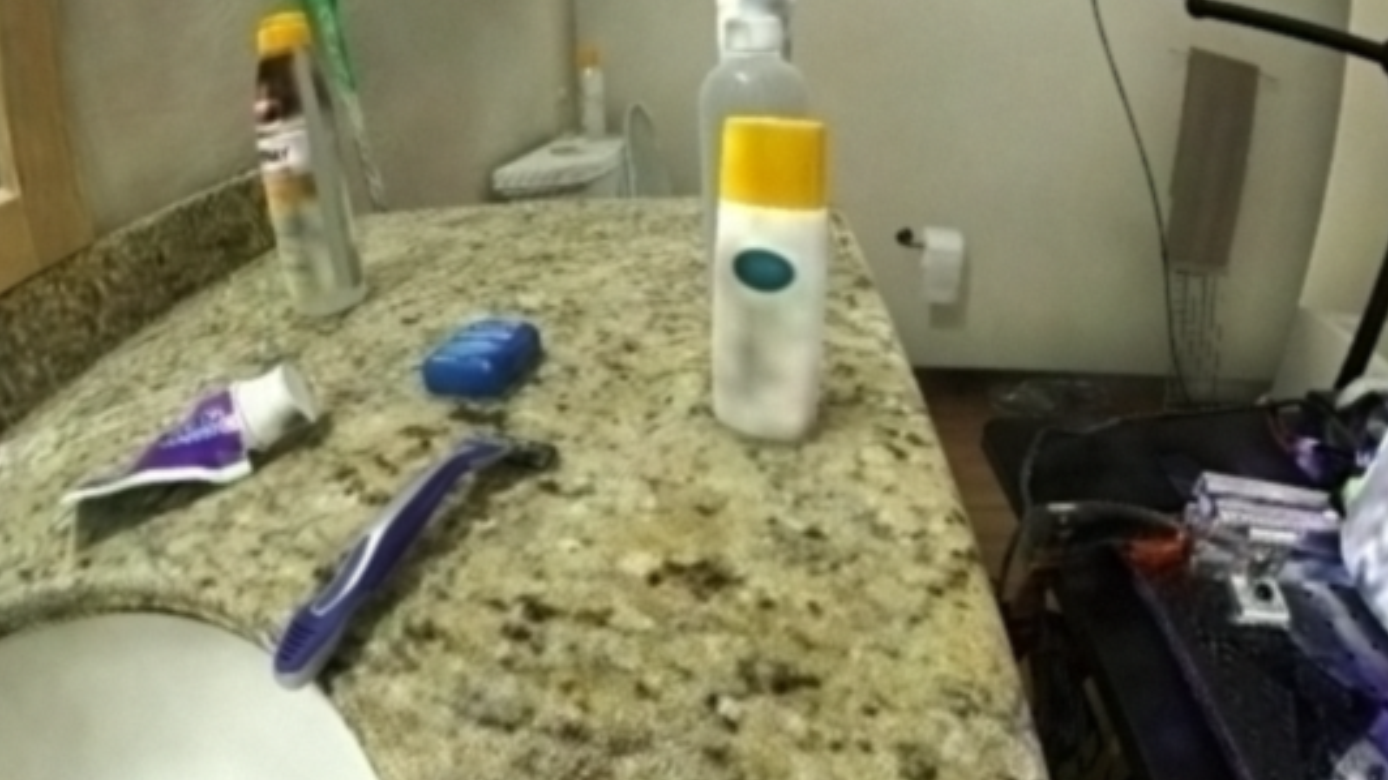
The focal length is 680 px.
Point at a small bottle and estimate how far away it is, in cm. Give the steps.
Pixel: (755, 397)
Endpoints: (712, 319), (824, 323)
Size in the image = √((824 - 712)² + (323 - 319)²) = 112 px
Physical size ≈ 4.1 cm
Depth = focal length × physical size / size in the image = 680 × 4.1 / 112 = 24.9 cm
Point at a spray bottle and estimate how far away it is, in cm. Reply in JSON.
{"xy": [314, 275], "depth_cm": 36.0}
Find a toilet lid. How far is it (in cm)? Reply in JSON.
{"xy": [648, 155], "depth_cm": 125.1}
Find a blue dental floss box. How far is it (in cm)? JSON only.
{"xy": [483, 369], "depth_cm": 27.3}
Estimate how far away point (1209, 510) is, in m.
0.314
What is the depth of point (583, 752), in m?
0.139
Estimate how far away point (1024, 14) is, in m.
1.427
